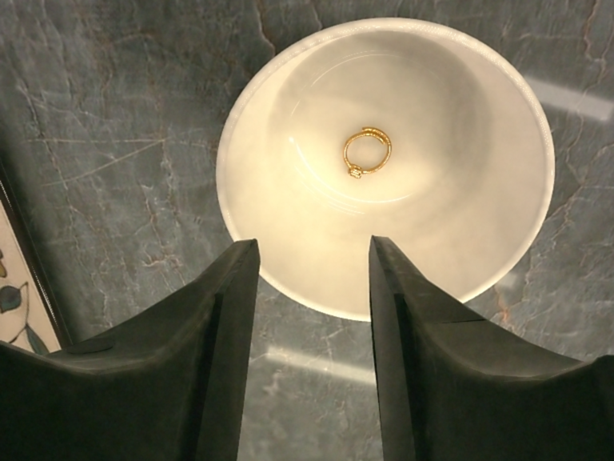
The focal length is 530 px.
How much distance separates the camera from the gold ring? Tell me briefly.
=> Around 234 mm.
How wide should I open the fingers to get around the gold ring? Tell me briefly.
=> Best guess: 22 mm.
